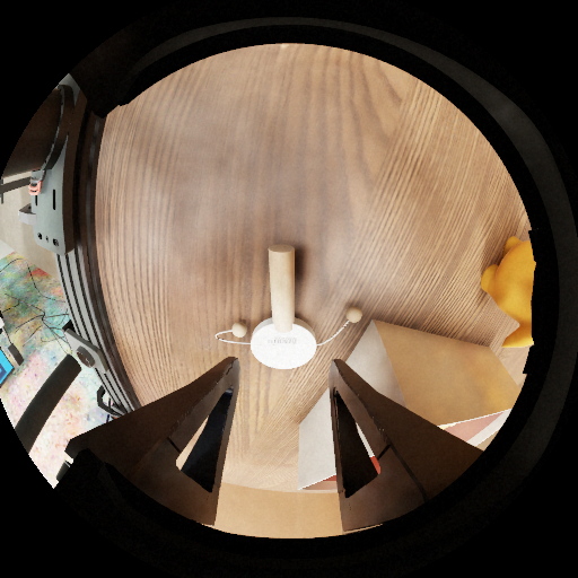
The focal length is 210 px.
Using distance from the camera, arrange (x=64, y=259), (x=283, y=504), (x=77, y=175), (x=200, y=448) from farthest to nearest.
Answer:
(x=283, y=504) → (x=64, y=259) → (x=77, y=175) → (x=200, y=448)

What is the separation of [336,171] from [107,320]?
256mm

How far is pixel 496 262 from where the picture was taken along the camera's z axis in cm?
12.3

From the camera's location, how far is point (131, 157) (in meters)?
0.10

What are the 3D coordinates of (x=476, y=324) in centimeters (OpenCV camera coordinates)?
(19.2, 3.6, 15.5)

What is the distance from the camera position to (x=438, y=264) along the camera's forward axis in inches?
5.11

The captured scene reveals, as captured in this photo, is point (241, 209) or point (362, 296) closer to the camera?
point (241, 209)

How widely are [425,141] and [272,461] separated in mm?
536

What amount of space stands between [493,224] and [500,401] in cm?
14.3

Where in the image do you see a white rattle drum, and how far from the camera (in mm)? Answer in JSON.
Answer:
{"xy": [280, 342], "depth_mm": 153}

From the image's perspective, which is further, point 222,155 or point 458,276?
point 458,276

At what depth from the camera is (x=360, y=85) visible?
0.256 ft

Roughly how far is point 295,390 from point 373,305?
120 mm

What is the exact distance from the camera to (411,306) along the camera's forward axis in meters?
0.15

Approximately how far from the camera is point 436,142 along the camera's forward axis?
8.9 centimetres

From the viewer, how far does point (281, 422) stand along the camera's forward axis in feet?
0.80

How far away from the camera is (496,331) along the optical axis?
0.16 m

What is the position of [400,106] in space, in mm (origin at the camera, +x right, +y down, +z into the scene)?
(67, -110, 82)
